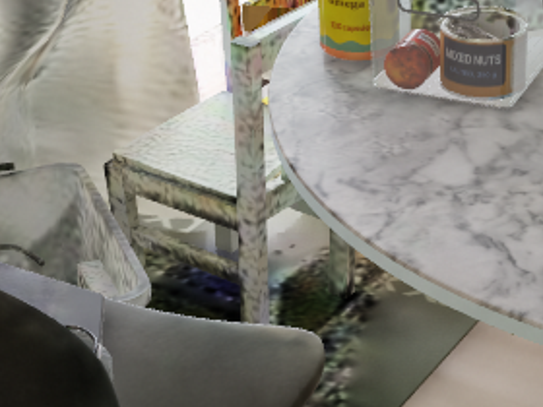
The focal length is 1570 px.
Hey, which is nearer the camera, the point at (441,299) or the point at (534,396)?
the point at (441,299)
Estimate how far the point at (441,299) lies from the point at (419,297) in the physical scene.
1.35m
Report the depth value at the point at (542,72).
1.52m
